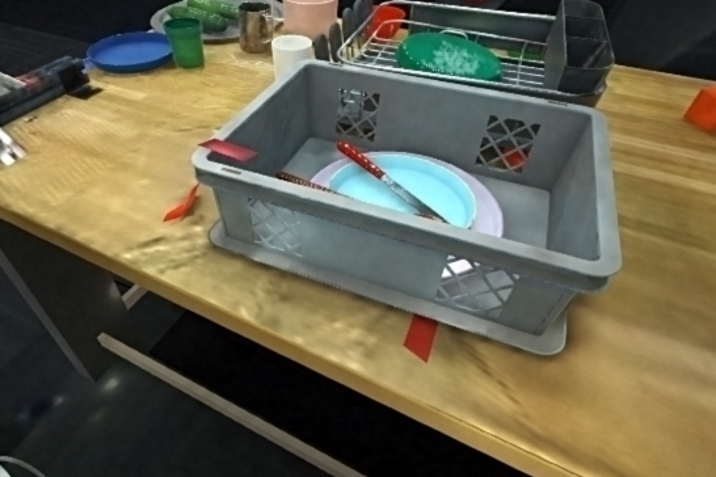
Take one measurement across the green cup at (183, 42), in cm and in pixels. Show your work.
Real size ~ 10.2 cm
Edges: (181, 17), (185, 67)
Size in the image = sqrt((185 - 181)**2 + (67 - 17)**2) = 50 px
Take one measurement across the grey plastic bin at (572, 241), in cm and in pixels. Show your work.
Real size ~ 39.9 cm
Edges: (231, 120), (620, 249)
Size in the image = sqrt((620 - 231)**2 + (249 - 120)**2) = 410 px
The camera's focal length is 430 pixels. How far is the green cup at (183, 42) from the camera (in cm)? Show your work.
Distance = focal length * real size / size in the image = 430 * 10.2 / 50 = 87.7 cm
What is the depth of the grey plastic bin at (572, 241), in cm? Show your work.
Distance = focal length * real size / size in the image = 430 * 39.9 / 410 = 41.8 cm
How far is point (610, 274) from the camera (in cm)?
32.9
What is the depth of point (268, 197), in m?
0.428
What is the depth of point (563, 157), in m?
0.554
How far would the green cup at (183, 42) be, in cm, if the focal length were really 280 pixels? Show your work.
Distance = focal length * real size / size in the image = 280 * 10.2 / 50 = 57.1 cm
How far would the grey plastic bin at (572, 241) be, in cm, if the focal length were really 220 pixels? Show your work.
Distance = focal length * real size / size in the image = 220 * 39.9 / 410 = 21.4 cm
